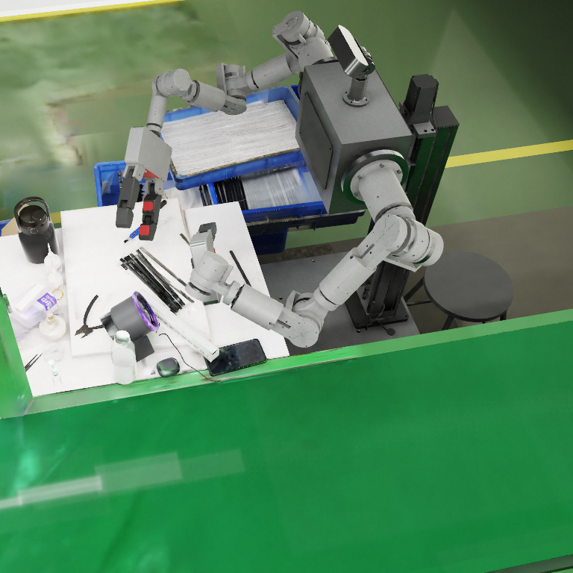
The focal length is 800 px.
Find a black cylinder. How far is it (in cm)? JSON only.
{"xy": [121, 315], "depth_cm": 209.2}
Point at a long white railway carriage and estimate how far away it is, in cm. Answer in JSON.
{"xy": [196, 342], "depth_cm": 215.8}
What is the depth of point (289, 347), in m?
2.632
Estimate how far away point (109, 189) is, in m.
3.179
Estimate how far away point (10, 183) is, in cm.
370.3
